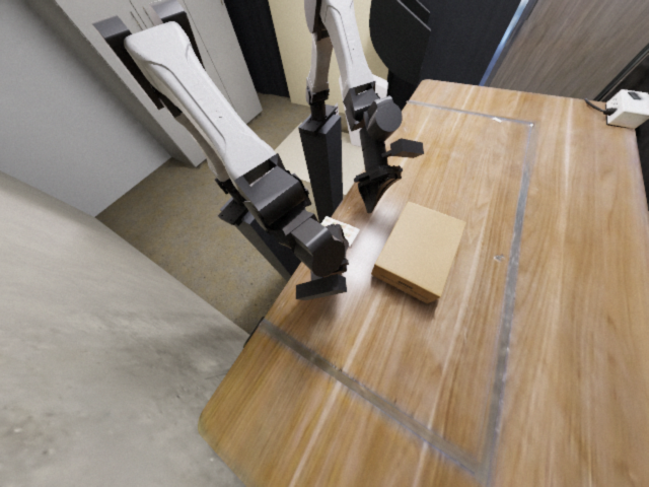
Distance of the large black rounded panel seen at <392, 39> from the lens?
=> Roughly 1371 mm.
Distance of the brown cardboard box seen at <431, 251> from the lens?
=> Roughly 427 mm.
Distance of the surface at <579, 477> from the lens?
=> Roughly 300 mm.
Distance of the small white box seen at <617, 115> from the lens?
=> Roughly 625 mm.
